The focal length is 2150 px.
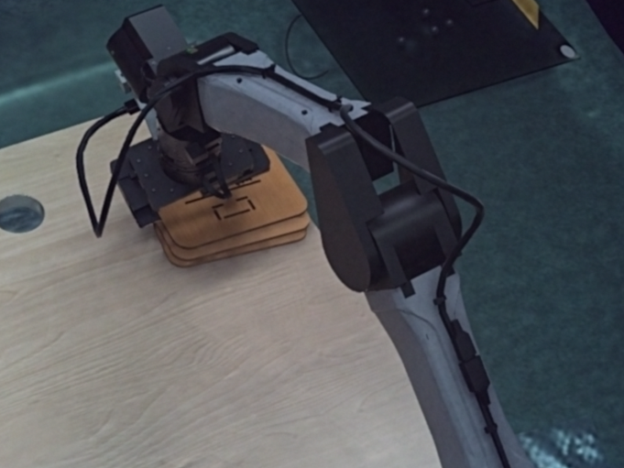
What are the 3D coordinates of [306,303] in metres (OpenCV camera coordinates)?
(-0.005, 0.065, 2.000)

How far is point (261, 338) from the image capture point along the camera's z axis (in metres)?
1.967

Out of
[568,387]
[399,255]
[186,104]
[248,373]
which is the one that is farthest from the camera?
[568,387]

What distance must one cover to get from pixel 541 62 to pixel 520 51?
3.7cm

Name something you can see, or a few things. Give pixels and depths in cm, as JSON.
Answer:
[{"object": "orange brown wooden slotted board", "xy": [237, 240], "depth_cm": 203.4}]

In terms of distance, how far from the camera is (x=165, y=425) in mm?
1890

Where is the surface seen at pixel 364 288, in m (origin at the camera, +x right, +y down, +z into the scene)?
(0.040, 0.041, 1.643)

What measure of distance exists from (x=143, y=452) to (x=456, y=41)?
4.956 ft

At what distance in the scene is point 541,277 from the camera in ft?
9.672

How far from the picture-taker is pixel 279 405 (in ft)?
6.290

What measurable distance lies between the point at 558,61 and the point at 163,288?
137.9cm

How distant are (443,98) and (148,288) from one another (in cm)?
124.6

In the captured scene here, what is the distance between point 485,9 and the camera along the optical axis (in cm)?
330.8

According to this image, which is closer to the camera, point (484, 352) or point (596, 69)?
point (484, 352)

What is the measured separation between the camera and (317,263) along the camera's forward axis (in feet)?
6.678

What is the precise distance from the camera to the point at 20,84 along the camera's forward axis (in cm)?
312.2

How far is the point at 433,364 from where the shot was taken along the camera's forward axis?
1.651 m

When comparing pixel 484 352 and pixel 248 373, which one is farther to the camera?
pixel 484 352
